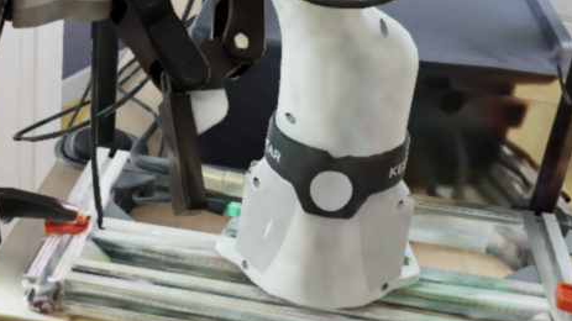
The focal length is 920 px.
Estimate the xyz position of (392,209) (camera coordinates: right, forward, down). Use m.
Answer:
(0.089, 0.789, 0.041)

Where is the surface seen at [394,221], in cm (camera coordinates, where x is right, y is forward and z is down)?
(9.2, 79.6, 5.2)

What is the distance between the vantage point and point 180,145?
0.925 feet

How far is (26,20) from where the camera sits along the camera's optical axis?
284mm

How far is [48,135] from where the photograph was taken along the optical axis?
91.7 centimetres

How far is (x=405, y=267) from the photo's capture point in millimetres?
850

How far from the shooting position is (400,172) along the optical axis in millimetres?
780

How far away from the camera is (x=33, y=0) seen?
0.901ft

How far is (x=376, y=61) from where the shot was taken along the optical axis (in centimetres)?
70.6

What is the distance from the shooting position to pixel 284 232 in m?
0.783

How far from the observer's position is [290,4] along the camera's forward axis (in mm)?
693
